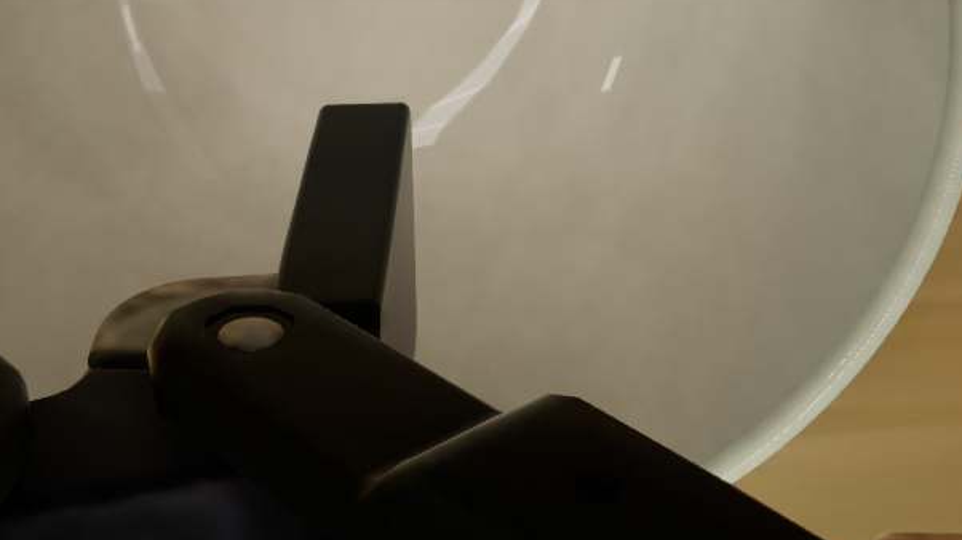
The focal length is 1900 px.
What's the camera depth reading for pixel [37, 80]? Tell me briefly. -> It's 0.241 meters away.
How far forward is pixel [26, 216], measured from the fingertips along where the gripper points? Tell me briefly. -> 0.061 meters from the fingertips.
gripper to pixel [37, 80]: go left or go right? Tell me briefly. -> For pixel [37, 80], it's left.
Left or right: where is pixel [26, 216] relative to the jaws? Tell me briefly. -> My answer: left.
